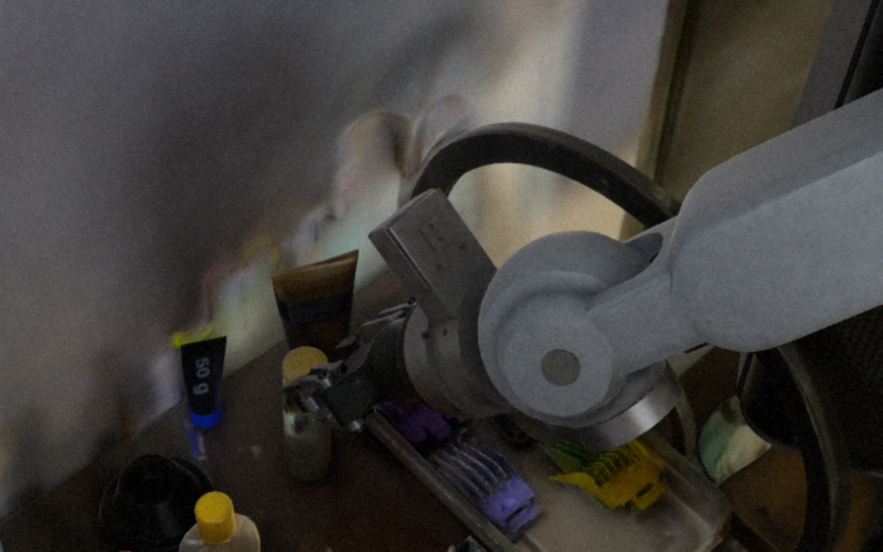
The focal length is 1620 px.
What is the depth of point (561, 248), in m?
0.781
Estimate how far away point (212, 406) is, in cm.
113.4
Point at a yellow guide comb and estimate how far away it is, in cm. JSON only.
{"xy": [628, 478], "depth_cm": 110.6}
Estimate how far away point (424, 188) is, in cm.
117.4
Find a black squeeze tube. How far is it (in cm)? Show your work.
Position in the image: (204, 393)
Edges: (183, 375), (221, 375)
Span in the image = 221 - 183 = 38 px
True span ≈ 2.7 cm
Distance from the camera = focal length · true span / span in the image = 1620 · 2.7 / 38 = 115.1 cm
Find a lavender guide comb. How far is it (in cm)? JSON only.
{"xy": [498, 510], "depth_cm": 109.1}
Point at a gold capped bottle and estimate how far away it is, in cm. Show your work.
Position in the image: (298, 438)
Edges: (284, 439), (330, 439)
Span in the image = 330 - 284 = 46 px
True span ≈ 3.2 cm
Distance from the camera = focal length · true span / span in the image = 1620 · 3.2 / 46 = 112.7 cm
